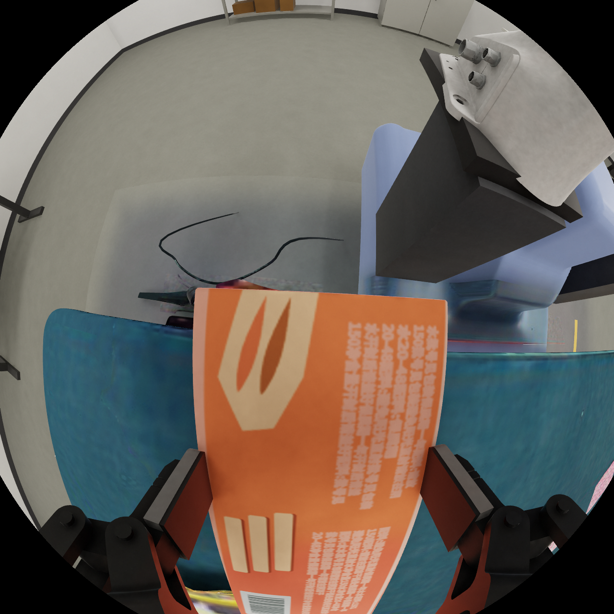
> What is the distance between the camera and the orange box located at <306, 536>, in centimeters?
Around 6.5 centimeters.
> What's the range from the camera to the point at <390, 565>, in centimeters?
Around 6.2 centimeters.
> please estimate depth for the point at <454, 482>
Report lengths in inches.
Around 1.9 inches.
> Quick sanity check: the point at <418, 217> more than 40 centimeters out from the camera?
No.
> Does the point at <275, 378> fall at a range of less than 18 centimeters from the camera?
Yes.
